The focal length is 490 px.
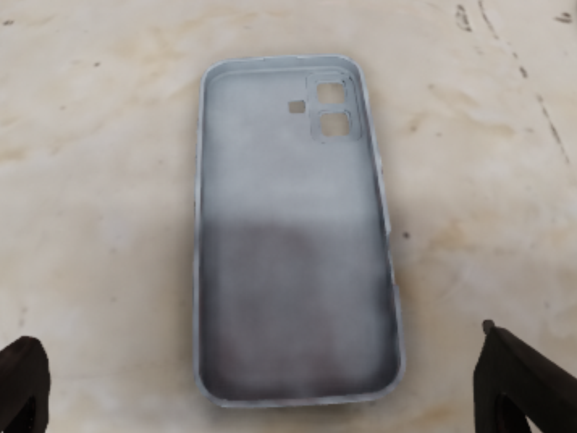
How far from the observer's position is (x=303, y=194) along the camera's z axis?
197mm

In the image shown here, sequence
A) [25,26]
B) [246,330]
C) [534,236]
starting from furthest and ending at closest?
[25,26] → [534,236] → [246,330]

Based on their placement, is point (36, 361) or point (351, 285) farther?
point (351, 285)

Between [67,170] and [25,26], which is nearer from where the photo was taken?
[67,170]

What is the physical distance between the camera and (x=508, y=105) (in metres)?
0.23

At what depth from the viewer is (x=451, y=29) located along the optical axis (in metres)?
0.24

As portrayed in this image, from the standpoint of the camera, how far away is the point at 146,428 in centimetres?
16.2

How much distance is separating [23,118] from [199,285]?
0.13m

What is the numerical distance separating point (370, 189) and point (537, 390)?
0.13 m

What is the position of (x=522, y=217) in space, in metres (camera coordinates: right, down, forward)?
(0.104, 0.002, 0.201)

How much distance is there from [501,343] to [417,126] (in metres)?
0.14

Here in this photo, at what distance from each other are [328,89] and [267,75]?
0.097 ft

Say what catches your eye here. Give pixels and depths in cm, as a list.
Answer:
- blue phone case [265, 199]: 19.7 cm

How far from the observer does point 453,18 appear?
24.8 cm

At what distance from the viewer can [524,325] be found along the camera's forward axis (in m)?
0.18

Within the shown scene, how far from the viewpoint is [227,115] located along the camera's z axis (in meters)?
0.21

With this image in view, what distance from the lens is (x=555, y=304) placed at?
0.610ft

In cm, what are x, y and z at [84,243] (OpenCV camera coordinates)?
(-8.3, 1.2, 18.9)
